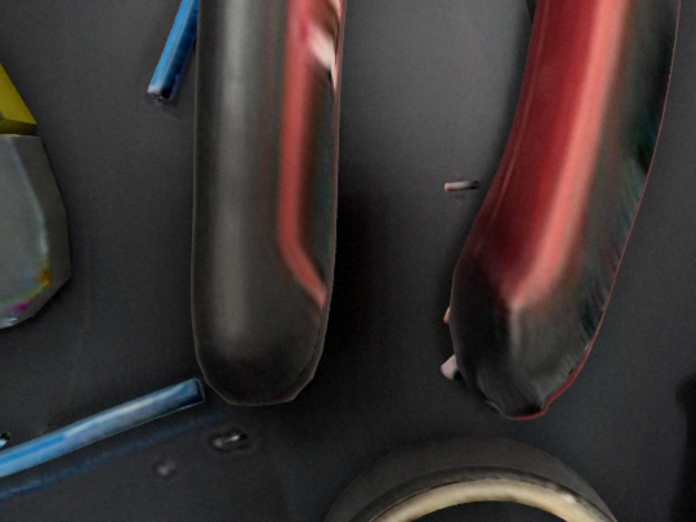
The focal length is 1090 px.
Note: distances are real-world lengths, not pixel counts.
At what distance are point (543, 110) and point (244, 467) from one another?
6.4 centimetres

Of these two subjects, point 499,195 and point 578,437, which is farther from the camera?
point 578,437

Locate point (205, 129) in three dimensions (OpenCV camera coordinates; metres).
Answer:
(-0.016, -0.015, 0.126)

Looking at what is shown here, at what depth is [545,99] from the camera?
12.7 centimetres

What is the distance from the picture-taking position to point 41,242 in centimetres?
13.6

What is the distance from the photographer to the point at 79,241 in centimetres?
14.9

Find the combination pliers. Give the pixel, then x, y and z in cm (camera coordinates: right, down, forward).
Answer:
(514,266), at (1.9, 0.1, 12.6)

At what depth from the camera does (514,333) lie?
12.6cm

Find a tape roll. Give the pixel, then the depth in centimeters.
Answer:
(371, 518), 13.6 centimeters

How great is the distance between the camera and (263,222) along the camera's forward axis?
124 millimetres

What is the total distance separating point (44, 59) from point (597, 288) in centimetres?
7.8

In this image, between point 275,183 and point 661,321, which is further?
point 661,321

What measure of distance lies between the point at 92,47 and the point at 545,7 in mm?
60

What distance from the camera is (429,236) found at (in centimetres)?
14.9

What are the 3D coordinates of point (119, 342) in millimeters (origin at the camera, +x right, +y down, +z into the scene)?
(-31, 11, 150)

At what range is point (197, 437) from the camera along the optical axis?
0.496ft

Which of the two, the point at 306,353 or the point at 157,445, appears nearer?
the point at 306,353

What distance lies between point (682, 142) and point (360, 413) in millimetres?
57

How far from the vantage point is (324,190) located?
12.7 cm
